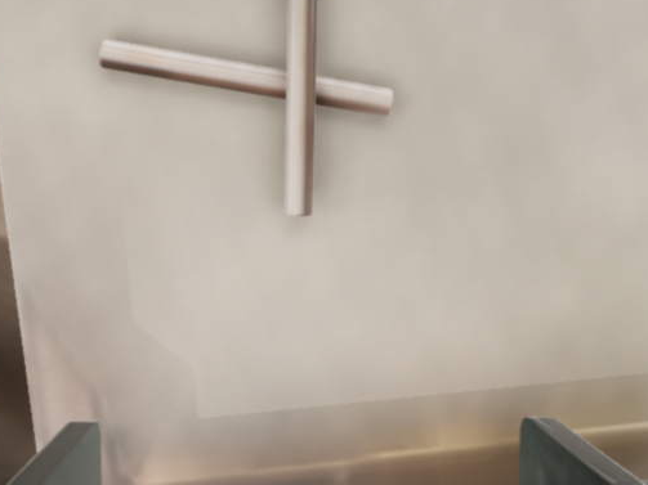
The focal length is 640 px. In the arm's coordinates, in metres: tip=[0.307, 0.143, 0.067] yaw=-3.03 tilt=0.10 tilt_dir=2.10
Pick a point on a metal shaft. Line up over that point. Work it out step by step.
Metal shaft: pixel (303, 79)
Going straight down, the gripper lands at: (275, 294)
Offset right in the picture ≈ 0.011 m
Offset up in the picture ≈ 0.094 m
Picture right, in the arm's axes = (cos(yaw), sin(yaw)) = (cos(-3.03), sin(-3.03)) = (-0.994, -0.111)
Picture up, in the arm's axes = (-sin(yaw), cos(yaw)) = (0.111, -0.994)
Move = offset right × picture right + offset up × picture up = 0.011 × (-0.994, -0.111) + 0.094 × (0.111, -0.994) = (0.000, -0.095) m
Goal = tip + move = (0.307, 0.143) + (0.000, -0.095) = (0.307, 0.048) m
Distance to move = √(0.000² + (-0.095)²) = 0.095 m
Already lined up (within 0.02 m)? 0.095 ≥ 0.02, so no
